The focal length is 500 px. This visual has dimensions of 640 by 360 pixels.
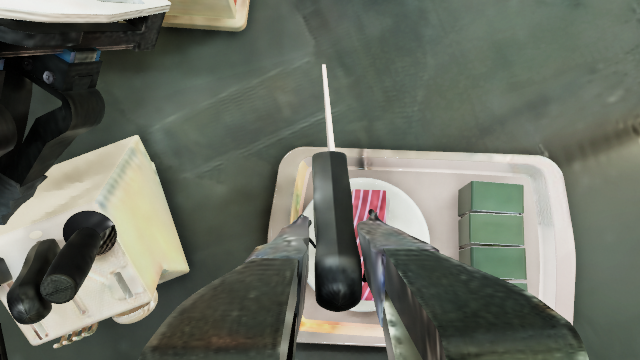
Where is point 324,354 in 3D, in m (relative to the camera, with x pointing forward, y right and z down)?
(0.368, 0.003, 0.128)

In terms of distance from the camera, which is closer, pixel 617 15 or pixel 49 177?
pixel 49 177

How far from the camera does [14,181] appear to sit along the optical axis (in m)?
0.22

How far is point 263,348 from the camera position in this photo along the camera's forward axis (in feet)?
0.24

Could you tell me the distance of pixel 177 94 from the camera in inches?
16.24

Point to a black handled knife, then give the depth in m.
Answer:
(333, 264), 0.129 m

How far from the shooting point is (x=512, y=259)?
340mm

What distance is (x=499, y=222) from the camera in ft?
1.13

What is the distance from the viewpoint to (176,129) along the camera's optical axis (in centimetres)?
40.6

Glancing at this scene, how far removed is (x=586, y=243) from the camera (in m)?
0.38

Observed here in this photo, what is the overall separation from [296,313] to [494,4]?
37.9 cm

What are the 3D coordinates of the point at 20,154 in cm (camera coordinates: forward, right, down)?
(21.9, -13.1, -1.1)

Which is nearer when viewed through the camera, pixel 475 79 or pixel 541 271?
pixel 541 271

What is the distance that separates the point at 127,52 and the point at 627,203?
0.42 m

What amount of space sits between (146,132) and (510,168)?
0.29m

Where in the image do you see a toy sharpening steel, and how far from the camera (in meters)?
(95,235), 0.249 meters

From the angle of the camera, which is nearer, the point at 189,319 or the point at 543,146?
the point at 189,319

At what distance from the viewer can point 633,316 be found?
368mm

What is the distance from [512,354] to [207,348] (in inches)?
1.75
